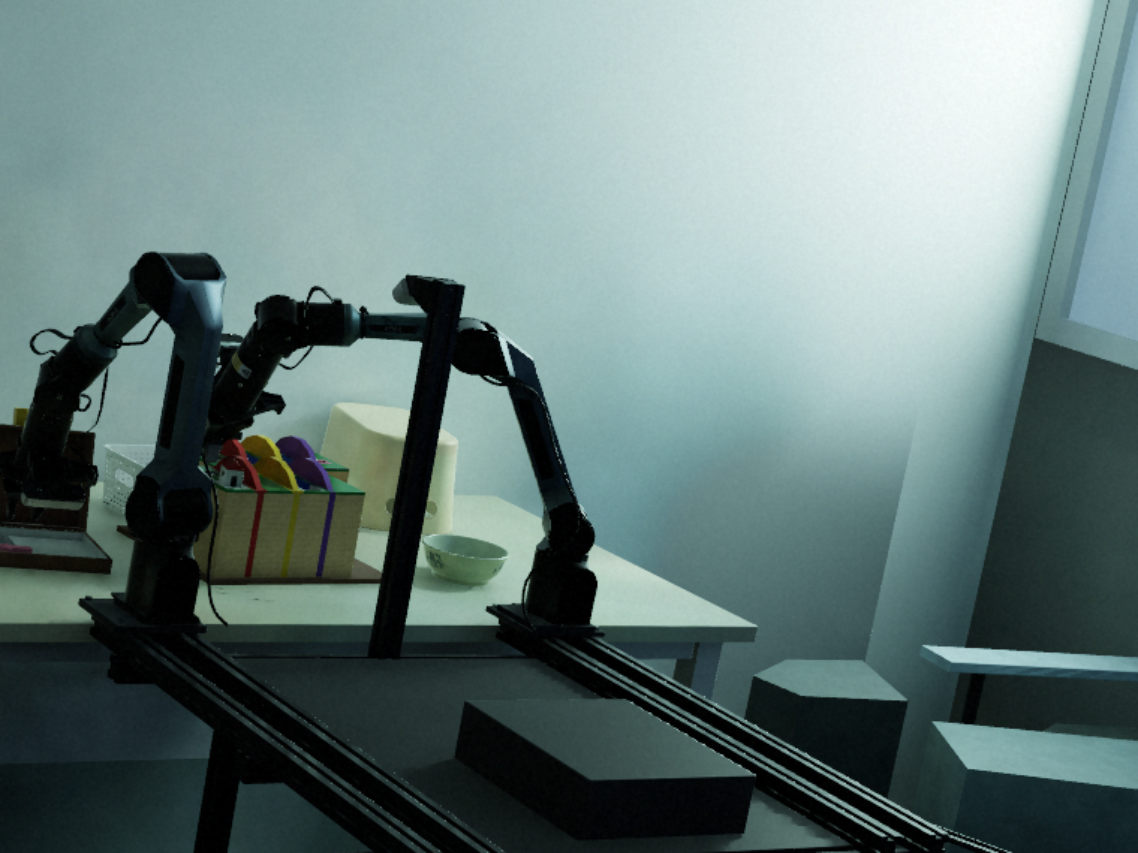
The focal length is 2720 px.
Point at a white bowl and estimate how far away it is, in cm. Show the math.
Location: (466, 561)
Edge pixels: (423, 552), (501, 568)
Apparent size = √((501 − 423)² + (568 − 552)²) = 80 px
Actual size ≈ 11.3 cm
Depth = focal length × actual size / apparent size = 2720 × 11.3 / 80 = 384.2 cm
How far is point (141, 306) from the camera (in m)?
3.31
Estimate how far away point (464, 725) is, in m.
3.09
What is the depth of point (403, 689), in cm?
334.6
